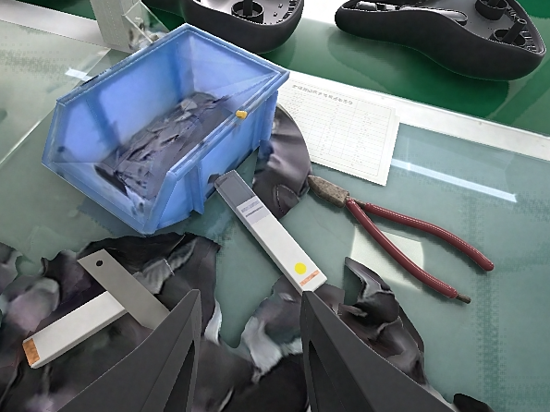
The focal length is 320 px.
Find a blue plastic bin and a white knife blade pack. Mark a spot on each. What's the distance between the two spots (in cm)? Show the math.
Blue plastic bin: pixel (111, 117), depth ~ 27.3 cm
White knife blade pack: pixel (227, 182), depth ~ 28.1 cm
Gap in the image plane ~ 11.4 cm
Depth gap = 28.1 - 27.3 = 0.8 cm
Total distance = sqrt(gap in the image plane**2 + depth gap**2) = sqrt(11.4**2 + 0.8**2) = 11.4 cm
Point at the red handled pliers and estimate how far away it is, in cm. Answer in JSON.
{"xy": [339, 199], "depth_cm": 28.1}
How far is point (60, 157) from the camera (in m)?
0.251
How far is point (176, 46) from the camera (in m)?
0.293
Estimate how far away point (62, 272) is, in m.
0.230
